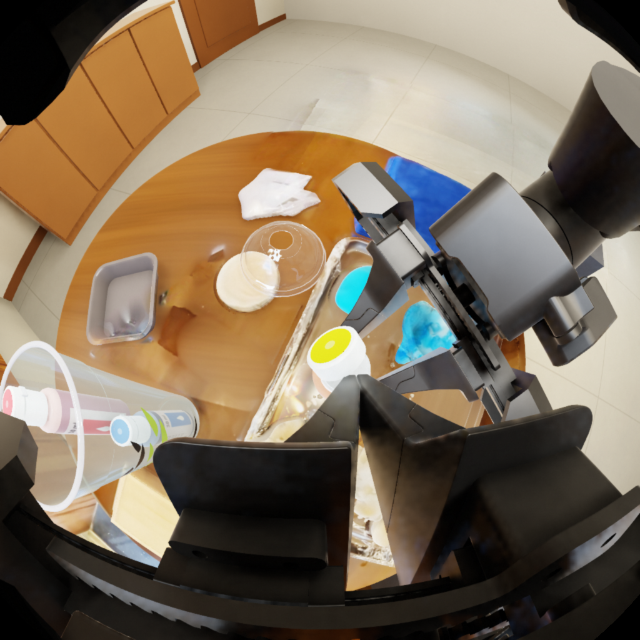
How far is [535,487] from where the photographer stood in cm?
2.9

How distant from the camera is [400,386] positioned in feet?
0.475

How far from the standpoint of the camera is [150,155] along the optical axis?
1.388m

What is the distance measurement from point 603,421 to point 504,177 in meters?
1.446

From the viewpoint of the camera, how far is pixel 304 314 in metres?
0.276

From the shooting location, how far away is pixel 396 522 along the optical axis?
5.7 centimetres

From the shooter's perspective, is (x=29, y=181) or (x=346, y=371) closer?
(x=346, y=371)

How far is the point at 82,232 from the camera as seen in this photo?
4.104ft

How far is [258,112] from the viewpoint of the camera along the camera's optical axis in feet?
4.751

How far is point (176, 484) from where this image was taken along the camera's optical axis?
35 millimetres

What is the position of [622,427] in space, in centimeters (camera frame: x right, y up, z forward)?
(166.5, -59.3, 88.6)

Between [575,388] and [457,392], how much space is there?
1305 mm

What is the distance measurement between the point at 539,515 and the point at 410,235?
132 millimetres

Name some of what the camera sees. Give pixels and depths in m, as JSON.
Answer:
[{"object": "grey plastic container", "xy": [120, 313], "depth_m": 0.296}, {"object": "round cream-colored disc", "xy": [229, 286], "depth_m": 0.298}, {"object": "white plastic bag", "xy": [262, 190], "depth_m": 0.322}]

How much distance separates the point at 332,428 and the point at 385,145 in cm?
163.8

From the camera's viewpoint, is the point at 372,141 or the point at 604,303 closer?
the point at 604,303

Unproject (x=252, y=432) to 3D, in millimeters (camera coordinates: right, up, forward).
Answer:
(-62, -102, 247)

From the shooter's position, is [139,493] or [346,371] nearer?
[346,371]
